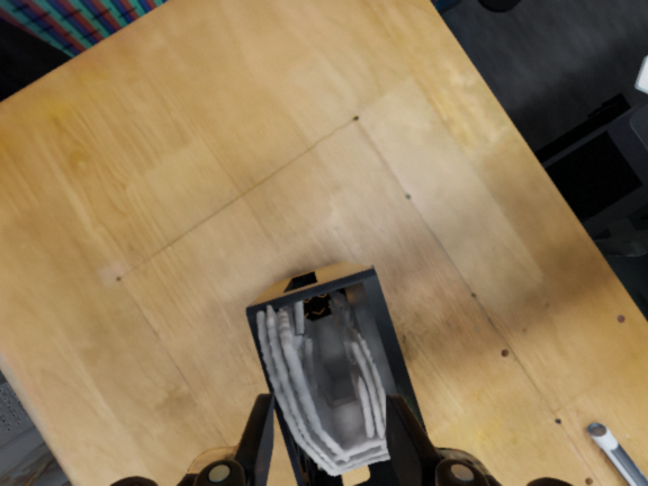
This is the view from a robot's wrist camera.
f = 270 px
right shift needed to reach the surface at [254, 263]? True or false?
False
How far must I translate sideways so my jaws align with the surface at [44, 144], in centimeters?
Estimate: 29.1 centimeters to the left.
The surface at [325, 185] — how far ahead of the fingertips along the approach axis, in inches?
Close to 7.0 inches.
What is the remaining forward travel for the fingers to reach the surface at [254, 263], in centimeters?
About 17.5 centimeters, forward only.
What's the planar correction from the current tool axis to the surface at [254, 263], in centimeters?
It's 6.8 centimeters to the left and 5.3 centimeters up in the gripper's frame.
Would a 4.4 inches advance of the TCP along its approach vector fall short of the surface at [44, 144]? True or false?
True
